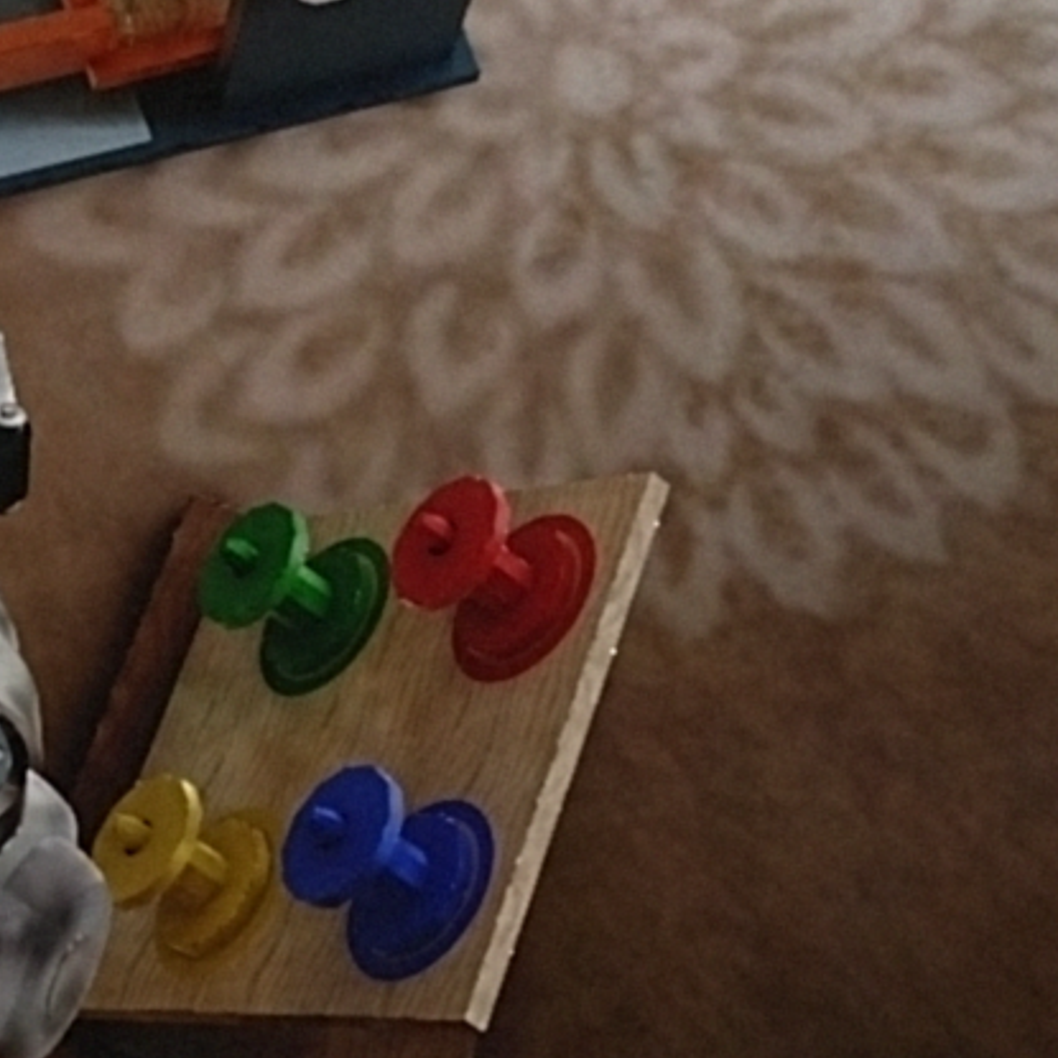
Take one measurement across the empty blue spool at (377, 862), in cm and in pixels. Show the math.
Actual span: about 5.9 cm
Edge pixels: (299, 808), (453, 915)
Apparent span = sqrt((453 - 299)^2 + (915 - 808)^2) = 188 px
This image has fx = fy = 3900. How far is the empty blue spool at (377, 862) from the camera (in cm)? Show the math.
Depth = focal length * actual span / apparent span = 3900 * 5.9 / 188 = 122.4 cm
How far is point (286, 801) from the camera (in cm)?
129.7
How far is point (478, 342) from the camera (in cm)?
147.2
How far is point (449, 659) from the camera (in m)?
1.275
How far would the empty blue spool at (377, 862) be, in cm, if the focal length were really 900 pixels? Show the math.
Depth = focal length * actual span / apparent span = 900 * 5.9 / 188 = 28.2 cm
